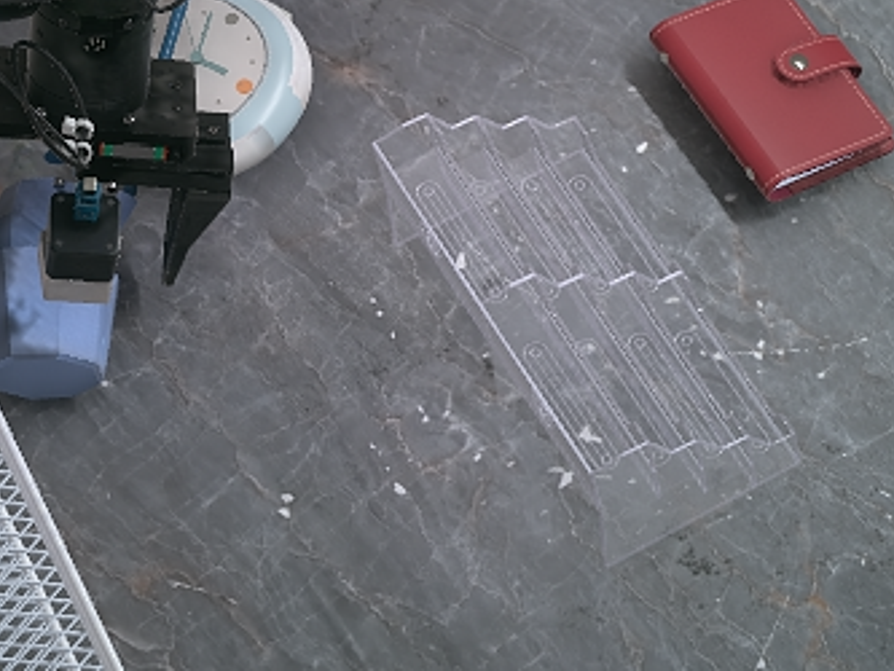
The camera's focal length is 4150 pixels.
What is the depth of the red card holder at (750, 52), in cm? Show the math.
Real span: about 10.8 cm
Edge pixels: (715, 0), (843, 174)
Span in pixels = sqrt((843 - 715)^2 + (174 - 0)^2) = 216 px
Distance = focal length * real span / span in pixels = 4150 * 10.8 / 216 = 207.5 cm
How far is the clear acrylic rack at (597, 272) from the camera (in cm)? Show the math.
Real span: about 21.7 cm
Edge pixels: (454, 123), (709, 512)
Span in pixels = sqrt((709 - 454)^2 + (512 - 123)^2) = 465 px
Distance = focal length * real span / span in pixels = 4150 * 21.7 / 465 = 193.7 cm
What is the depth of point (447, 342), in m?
1.951
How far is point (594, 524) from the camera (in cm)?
189.6
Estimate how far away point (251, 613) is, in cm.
188.6
